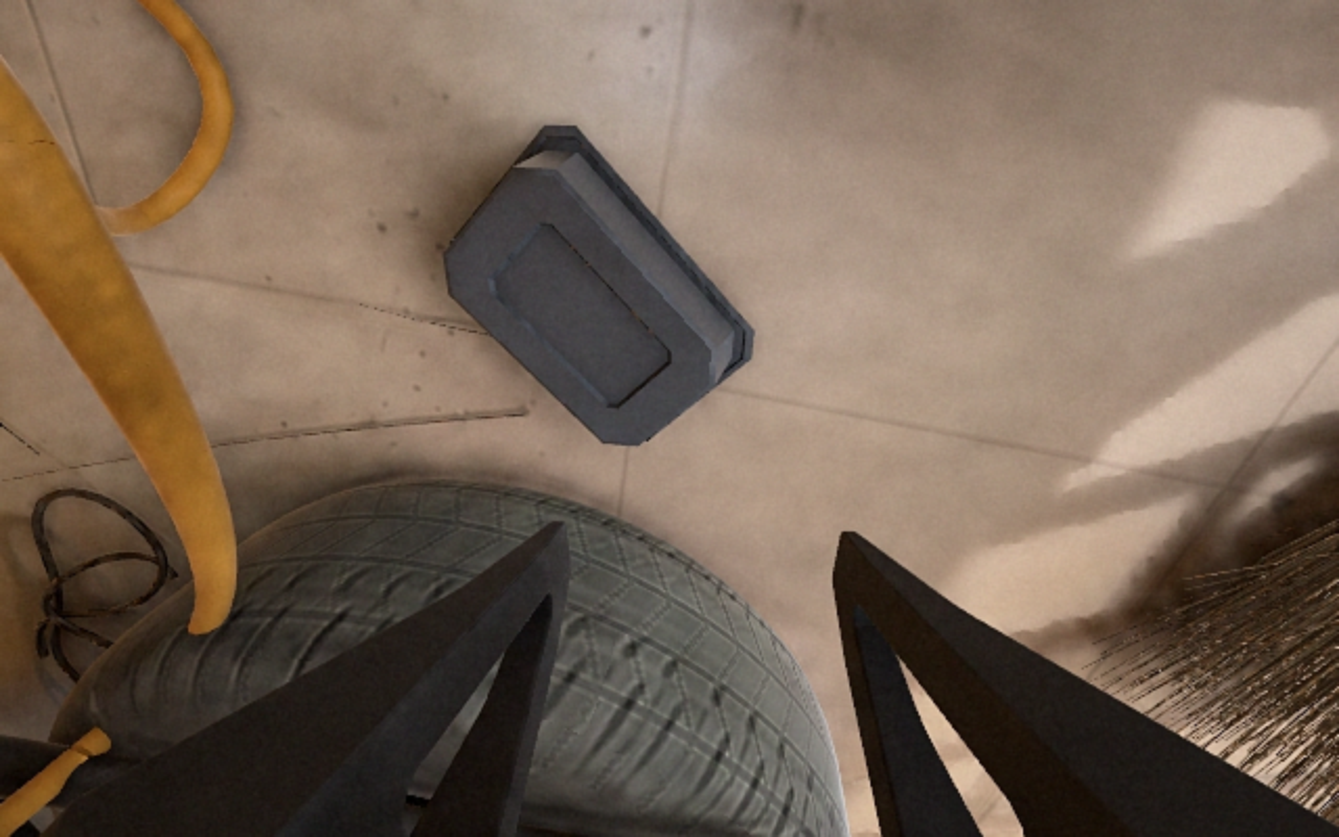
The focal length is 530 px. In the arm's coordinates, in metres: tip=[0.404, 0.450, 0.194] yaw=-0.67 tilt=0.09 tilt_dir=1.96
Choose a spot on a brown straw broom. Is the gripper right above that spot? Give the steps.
Brown straw broom: pixel (1302, 691)
Where the gripper would land: (732, 291)
Error right in the picture ≈ 0.347 m
Error up in the picture ≈ -0.206 m
Picture right, in the arm's axes = (cos(yaw), sin(yaw)) = (cos(-0.67), sin(-0.67)) = (0.784, -0.621)
Picture up, in the arm's axes = (-sin(yaw), cos(yaw)) = (0.621, 0.784)
Move = error right × picture right + error up × picture up = 0.347 × (0.784, -0.621) + (-0.206) × (0.621, 0.784) = (0.144, -0.377) m
Target = tip + move = (0.404, 0.450) + (0.144, -0.377) = (0.548, 0.073) m
Distance to move = √(0.144² + (-0.377)²) = 0.404 m
Lined up (within 0.02 m)? 0.404 ≥ 0.02, so no
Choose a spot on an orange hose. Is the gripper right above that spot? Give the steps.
Orange hose: pixel (114, 325)
Where the gripper would land: (732, 291)
Error right in the picture ≈ -0.117 m
Error up in the picture ≈ 0.045 m (measured in the arm's xy plane; from this camera angle, the point appears below the landing spot)
Picture right, in the arm's axes = (cos(yaw), sin(yaw)) = (cos(-0.67), sin(-0.67)) = (0.784, -0.621)
Picture up, in the arm's axes = (-sin(yaw), cos(yaw)) = (0.621, 0.784)
Move = error right × picture right + error up × picture up = -0.117 × (0.784, -0.621) + 0.045 × (0.621, 0.784) = (-0.064, 0.108) m
Target = tip + move = (0.404, 0.450) + (-0.064, 0.108) = (0.340, 0.558) m
Distance to move = √((-0.064)² + 0.108²) = 0.126 m
Lined up (within 0.02 m)? 0.126 ≥ 0.02, so no
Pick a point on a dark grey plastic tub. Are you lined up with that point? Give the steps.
Dark grey plastic tub: pixel (626, 277)
Where the gripper would land: (732, 291)
Error right in the picture ≈ -0.057 m
Error up in the picture ≈ 0.017 m
Picture right, in the arm's axes = (cos(yaw), sin(yaw)) = (cos(-0.67), sin(-0.67)) = (0.784, -0.621)
Picture up, in the arm's axes = (-sin(yaw), cos(yaw)) = (0.621, 0.784)
Move = error right × picture right + error up × picture up = -0.057 × (0.784, -0.621) + 0.017 × (0.621, 0.784) = (-0.034, 0.049) m
Target = tip + move = (0.404, 0.450) + (-0.034, 0.049) = (0.370, 0.499) m
Distance to move = √((-0.034)² + 0.049²) = 0.060 m
Lined up (within 0.02 m)? 0.060 ≥ 0.02, so no
